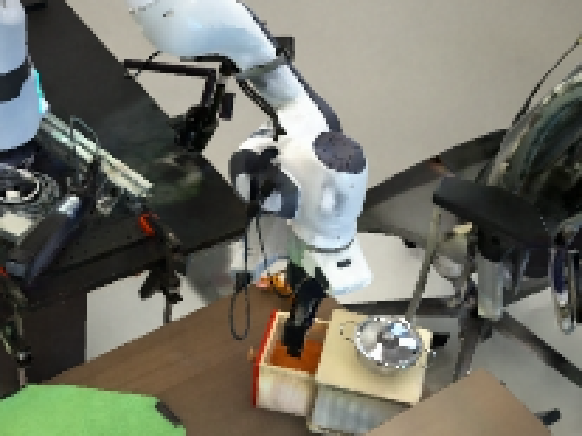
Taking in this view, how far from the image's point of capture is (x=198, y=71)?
7.595ft

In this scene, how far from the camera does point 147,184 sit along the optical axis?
2168 millimetres

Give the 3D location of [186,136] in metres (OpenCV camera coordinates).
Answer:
(-0.172, -0.134, 2.267)

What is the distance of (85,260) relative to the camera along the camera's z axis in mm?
2084

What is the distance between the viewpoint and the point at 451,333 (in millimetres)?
3135

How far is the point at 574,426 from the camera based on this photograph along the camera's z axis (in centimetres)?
297.5

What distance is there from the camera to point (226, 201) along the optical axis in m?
2.241

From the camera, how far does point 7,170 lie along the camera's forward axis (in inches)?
86.37

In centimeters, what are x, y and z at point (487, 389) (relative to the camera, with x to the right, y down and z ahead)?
(27.6, 24.0, 187.8)

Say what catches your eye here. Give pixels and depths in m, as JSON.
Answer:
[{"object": "silver round cookware", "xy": [403, 350], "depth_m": 1.895}]

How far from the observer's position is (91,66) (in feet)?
8.082
